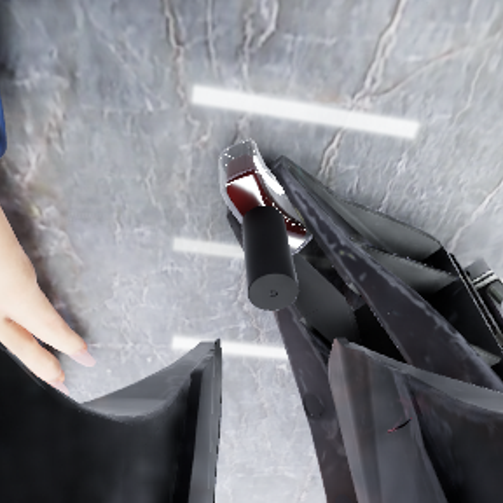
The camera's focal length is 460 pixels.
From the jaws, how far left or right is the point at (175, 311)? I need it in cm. left 4.2 cm
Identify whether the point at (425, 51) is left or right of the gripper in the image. right
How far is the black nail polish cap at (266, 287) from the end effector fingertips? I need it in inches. 0.6 in
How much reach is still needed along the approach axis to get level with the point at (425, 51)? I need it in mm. 79 mm
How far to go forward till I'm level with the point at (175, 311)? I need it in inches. 3.0 in
